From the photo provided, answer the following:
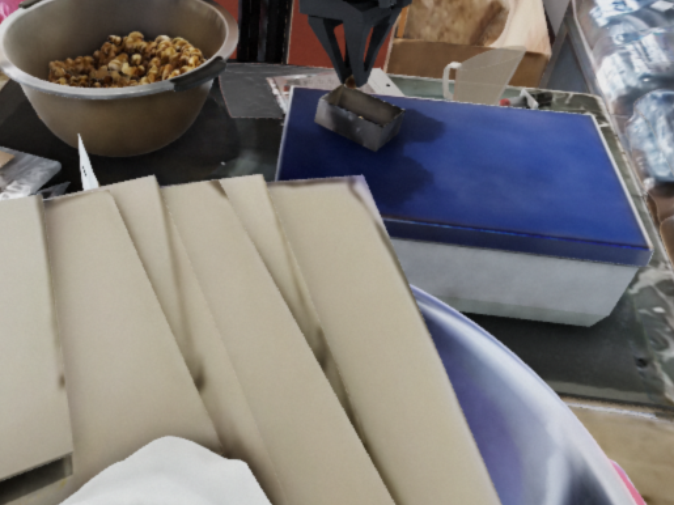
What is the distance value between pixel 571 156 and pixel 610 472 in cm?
44.8

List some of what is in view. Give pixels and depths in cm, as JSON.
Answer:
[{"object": "plastic scoop", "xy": [487, 68], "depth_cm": 90.4}, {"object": "metal bowl", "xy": [134, 9], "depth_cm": 91.4}, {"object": "small open box", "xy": [330, 111], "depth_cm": 70.5}]

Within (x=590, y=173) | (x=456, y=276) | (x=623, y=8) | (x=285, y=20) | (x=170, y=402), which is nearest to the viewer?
(x=170, y=402)

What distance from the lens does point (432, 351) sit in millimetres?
376

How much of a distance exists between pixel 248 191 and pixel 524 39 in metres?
1.27

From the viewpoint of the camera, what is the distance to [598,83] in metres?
1.77

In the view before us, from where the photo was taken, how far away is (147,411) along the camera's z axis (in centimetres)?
31.2

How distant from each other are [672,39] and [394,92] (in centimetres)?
105.7

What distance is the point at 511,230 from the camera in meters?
0.63

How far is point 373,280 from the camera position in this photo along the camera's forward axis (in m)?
0.40

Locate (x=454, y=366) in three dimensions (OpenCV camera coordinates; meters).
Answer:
(0.064, 0.065, 0.405)

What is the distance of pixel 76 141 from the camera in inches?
30.98

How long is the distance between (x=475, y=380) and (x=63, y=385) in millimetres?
224

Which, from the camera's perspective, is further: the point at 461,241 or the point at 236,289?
the point at 461,241

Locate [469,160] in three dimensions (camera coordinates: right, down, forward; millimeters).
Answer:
(126, -91, 706)

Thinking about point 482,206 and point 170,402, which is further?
point 482,206

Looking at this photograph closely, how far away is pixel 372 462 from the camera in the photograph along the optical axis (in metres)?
0.34

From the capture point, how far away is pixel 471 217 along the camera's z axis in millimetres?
640
